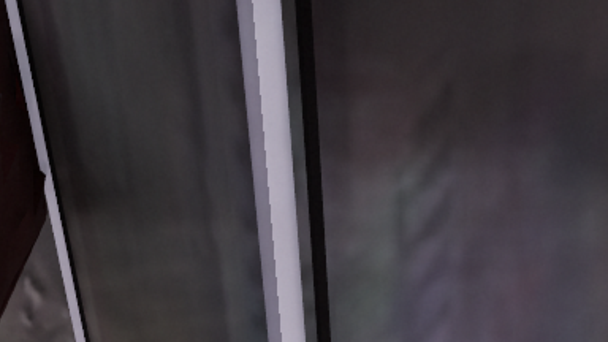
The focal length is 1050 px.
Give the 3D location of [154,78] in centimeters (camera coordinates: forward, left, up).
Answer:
(5.9, 0.8, 0.5)

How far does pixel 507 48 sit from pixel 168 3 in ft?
0.063

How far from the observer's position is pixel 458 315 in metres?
0.066

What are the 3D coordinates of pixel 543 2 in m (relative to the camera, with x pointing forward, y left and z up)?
(0.059, -0.014, 0.010)

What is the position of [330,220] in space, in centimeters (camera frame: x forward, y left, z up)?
(5.6, -0.1, -0.3)

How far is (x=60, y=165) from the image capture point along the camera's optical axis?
0.264 feet

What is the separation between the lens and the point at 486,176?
0.062 m

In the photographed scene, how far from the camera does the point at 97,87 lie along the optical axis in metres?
0.068

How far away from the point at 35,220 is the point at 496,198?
0.037m

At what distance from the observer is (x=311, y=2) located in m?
0.049

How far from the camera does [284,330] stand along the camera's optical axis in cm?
5.8

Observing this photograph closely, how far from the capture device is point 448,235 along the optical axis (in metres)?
0.063

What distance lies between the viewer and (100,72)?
66 mm

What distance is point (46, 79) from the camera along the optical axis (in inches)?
3.00
